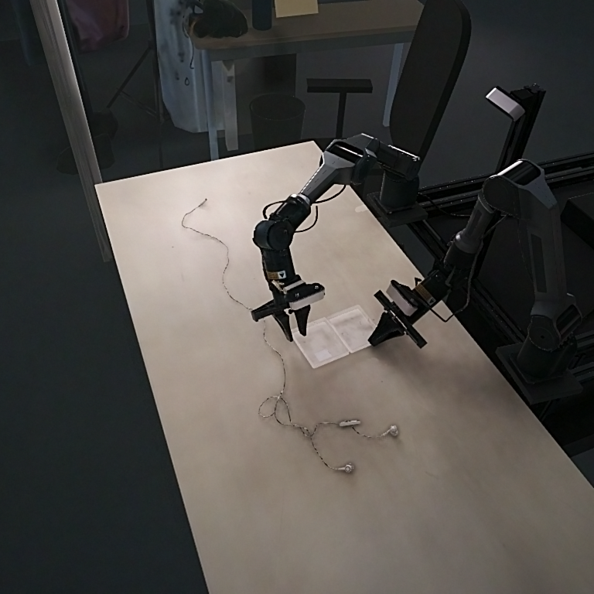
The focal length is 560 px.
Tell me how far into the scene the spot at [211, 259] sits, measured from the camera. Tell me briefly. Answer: I'd say 141.0 cm.
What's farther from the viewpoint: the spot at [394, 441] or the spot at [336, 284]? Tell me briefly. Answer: The spot at [336, 284] sits farther back.
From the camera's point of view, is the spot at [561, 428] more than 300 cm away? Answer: no
